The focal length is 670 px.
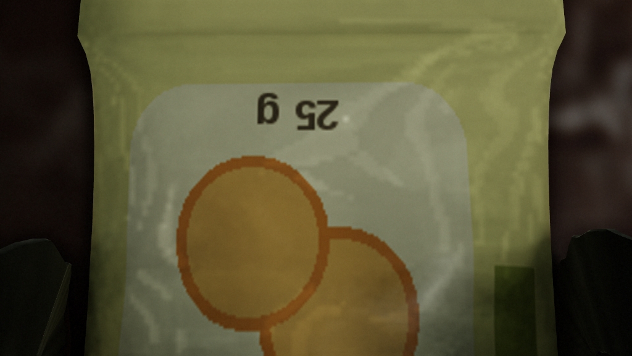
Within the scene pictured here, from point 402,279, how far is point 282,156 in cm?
1.7

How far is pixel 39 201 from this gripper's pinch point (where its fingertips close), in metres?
0.038

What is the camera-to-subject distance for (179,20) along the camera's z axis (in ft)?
0.263

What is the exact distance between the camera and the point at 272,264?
0.066 metres

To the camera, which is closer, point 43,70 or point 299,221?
point 299,221

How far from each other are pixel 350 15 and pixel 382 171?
22 mm

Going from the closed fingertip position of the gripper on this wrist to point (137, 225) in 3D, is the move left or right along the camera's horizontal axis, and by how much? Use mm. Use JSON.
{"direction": "left", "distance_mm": 19}

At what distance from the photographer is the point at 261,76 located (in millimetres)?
74

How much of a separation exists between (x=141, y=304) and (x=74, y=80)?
1.46 inches

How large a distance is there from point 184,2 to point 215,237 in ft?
0.100

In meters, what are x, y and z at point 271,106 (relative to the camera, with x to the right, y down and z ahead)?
(-0.005, -0.008, 0.072)

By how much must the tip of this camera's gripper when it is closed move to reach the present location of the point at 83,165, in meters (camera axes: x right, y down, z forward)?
(-0.030, -0.016, 0.010)

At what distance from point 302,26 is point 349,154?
19 millimetres

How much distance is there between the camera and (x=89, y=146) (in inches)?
3.43

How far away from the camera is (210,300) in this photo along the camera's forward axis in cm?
6.5

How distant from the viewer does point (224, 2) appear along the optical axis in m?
0.080

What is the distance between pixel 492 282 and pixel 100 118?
1.82 inches

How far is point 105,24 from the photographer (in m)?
0.080

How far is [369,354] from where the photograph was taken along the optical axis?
63 mm

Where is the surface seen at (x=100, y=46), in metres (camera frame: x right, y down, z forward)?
(-0.025, -0.016, 0.079)

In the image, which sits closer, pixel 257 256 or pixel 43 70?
pixel 257 256

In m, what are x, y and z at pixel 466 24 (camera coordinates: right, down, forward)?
(0.018, -0.018, 0.079)

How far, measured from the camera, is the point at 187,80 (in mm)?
74
